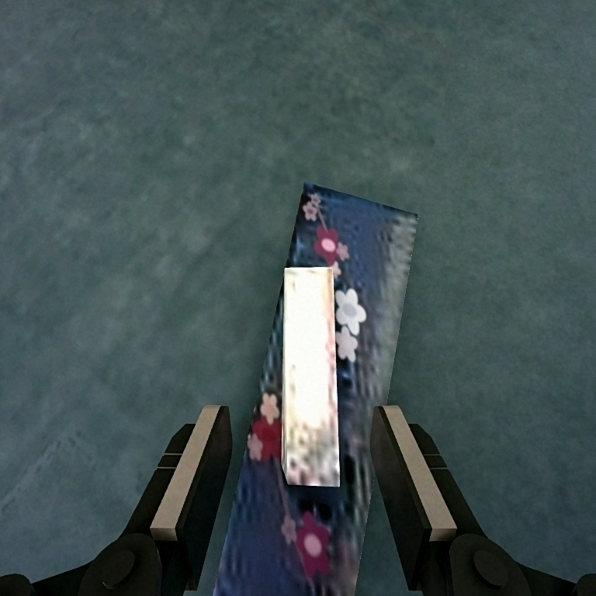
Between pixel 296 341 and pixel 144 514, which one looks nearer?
pixel 144 514

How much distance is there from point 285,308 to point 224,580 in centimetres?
9.7

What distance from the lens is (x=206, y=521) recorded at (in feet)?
0.238

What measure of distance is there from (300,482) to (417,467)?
48 mm

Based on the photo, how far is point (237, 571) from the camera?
101mm

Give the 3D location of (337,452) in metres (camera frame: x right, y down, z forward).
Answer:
(0.014, 0.055, 0.103)

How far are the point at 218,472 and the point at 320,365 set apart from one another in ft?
0.158

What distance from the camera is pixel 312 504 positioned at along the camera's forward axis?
106mm

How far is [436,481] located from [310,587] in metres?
0.069

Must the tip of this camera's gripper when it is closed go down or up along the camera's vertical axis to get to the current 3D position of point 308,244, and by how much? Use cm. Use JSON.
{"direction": "up", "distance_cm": 6.8}

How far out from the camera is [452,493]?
68 millimetres

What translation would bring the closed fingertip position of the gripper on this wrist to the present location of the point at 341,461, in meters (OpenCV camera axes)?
(0.015, 0.017, 0.017)

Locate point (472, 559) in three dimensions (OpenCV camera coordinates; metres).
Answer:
(0.031, 0.046, 0.051)

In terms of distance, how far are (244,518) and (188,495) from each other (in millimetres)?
55

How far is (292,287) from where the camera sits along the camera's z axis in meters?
0.117

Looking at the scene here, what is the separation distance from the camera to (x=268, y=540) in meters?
0.103

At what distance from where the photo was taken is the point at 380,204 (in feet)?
0.436

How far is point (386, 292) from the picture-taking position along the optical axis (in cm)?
12.4

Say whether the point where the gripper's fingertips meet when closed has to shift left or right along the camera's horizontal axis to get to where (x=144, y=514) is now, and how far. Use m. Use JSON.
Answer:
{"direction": "left", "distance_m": 0.035}

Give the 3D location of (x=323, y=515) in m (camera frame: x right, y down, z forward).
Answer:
(0.009, 0.079, 0.105)

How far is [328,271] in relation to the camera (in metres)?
0.119

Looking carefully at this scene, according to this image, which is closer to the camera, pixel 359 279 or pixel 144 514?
pixel 144 514

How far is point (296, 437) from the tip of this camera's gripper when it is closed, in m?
0.014

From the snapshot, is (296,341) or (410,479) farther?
(296,341)

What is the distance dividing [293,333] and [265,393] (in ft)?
0.088
